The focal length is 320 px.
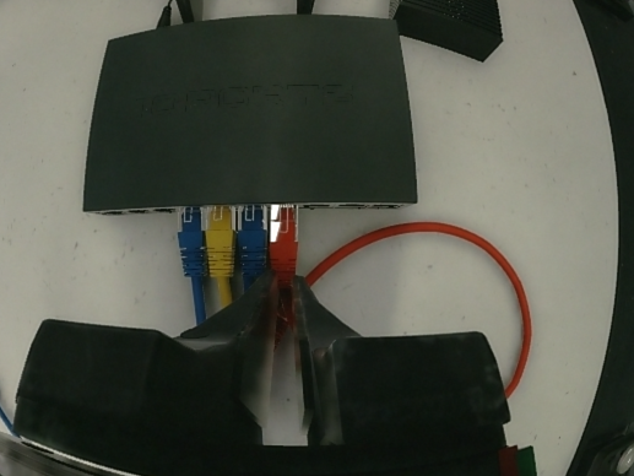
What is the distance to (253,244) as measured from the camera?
14.0 cm

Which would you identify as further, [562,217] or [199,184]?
[562,217]

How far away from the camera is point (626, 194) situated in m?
0.177

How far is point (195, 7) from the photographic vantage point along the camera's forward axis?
0.139 meters

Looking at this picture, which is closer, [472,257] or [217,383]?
[217,383]

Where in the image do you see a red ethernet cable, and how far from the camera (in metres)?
(404, 230), 0.158 metres

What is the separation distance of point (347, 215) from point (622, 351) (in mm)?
262

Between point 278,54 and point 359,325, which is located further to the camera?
point 359,325

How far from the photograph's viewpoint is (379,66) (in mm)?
139

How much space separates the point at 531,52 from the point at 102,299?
328 mm

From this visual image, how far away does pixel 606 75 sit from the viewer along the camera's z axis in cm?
18.1

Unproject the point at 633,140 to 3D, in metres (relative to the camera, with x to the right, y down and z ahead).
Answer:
(0.280, -0.087, 0.180)

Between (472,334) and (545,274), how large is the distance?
0.182 m

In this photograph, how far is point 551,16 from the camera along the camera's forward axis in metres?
0.179

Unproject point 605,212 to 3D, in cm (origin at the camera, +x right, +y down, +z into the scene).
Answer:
(21.5, -2.0, 17.4)

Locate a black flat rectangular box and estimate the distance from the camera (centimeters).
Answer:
(336, 149), 13.6 centimeters

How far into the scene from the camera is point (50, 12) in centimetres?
15.3

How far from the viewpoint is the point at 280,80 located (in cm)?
13.6

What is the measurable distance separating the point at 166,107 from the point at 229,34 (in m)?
0.048
